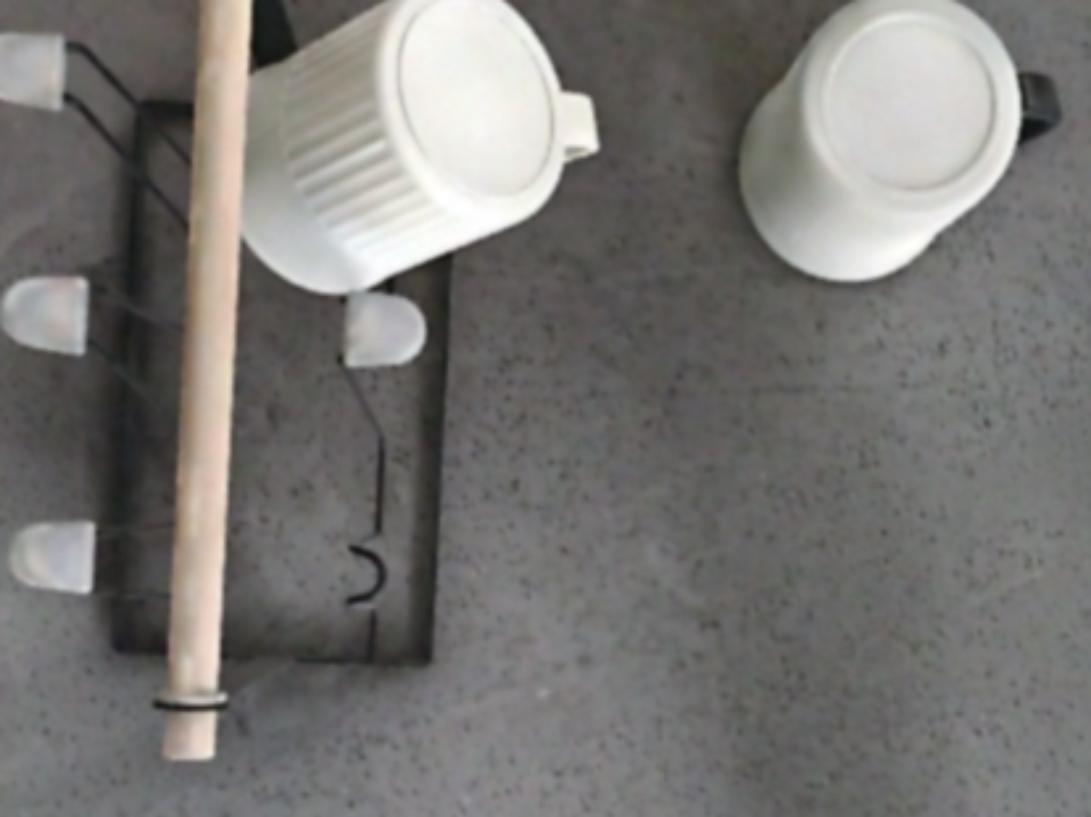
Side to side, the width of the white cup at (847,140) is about 8.4 centimetres.
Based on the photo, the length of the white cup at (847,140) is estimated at 11.8 centimetres.
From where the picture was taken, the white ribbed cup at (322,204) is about 41.3 centimetres away.
